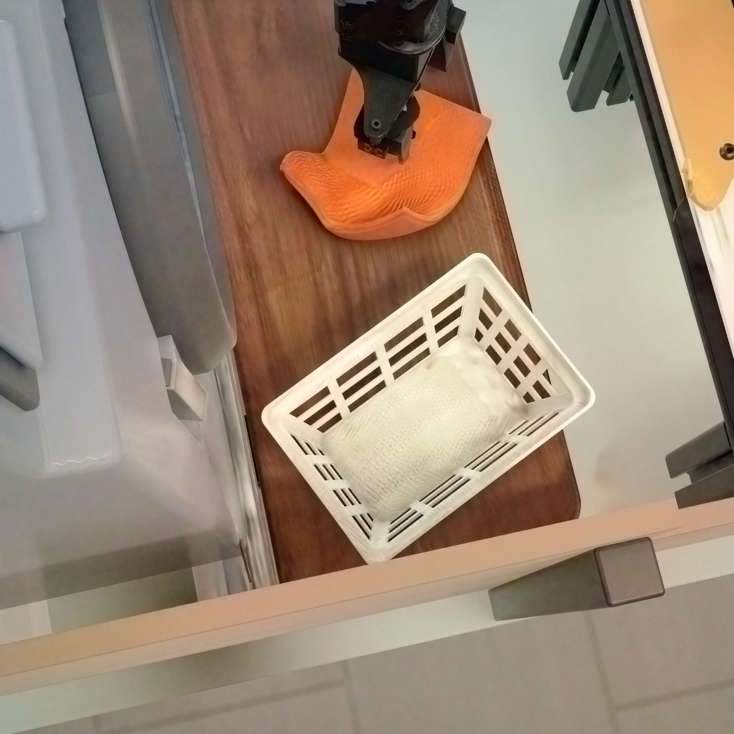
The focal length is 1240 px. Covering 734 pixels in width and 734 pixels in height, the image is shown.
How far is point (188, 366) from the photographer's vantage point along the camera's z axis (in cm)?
47.6

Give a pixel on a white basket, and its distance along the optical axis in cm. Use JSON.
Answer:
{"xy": [401, 452], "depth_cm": 68.8}

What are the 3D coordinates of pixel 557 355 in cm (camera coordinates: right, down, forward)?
(9.9, -0.6, 64.2)

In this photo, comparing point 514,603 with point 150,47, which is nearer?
point 150,47

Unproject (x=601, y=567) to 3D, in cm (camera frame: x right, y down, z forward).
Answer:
(7.6, 6.5, 40.2)

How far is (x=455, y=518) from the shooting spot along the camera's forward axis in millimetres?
682

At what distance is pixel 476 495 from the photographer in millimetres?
684

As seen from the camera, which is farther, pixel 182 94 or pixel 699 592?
pixel 699 592

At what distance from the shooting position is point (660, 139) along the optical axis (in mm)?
651

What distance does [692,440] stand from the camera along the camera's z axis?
2.327 feet

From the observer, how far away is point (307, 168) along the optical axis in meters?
0.706

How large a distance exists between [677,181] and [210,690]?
105.1cm

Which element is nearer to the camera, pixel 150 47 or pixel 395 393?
pixel 150 47

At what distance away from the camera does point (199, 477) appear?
1.558 feet

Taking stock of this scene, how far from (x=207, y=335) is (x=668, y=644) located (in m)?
1.192

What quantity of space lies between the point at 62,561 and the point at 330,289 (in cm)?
27.6

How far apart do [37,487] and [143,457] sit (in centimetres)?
3.7

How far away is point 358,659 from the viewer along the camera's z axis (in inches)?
59.45
